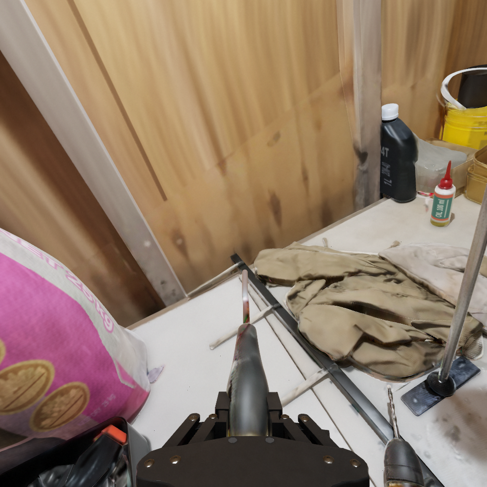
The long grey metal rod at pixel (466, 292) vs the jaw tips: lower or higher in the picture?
higher
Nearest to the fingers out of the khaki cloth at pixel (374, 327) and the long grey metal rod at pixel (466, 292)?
the long grey metal rod
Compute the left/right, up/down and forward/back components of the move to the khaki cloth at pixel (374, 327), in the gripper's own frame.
right 208 mm; down 27 mm; forward 304 mm
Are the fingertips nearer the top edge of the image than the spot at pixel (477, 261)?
no
